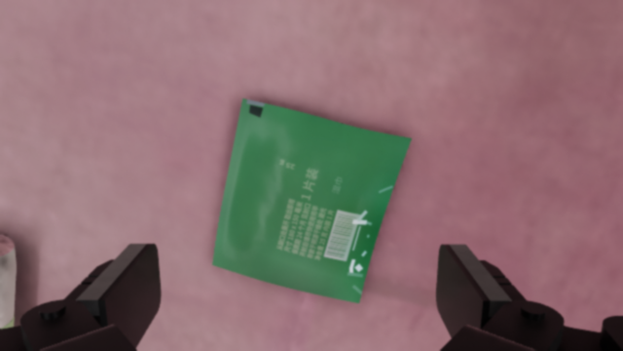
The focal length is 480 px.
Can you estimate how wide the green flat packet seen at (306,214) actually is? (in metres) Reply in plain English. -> The physical width of the green flat packet seen at (306,214) comes out to 0.084 m.
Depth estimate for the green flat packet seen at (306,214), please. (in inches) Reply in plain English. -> The green flat packet seen at (306,214) lies at roughly 9.7 in from the camera.
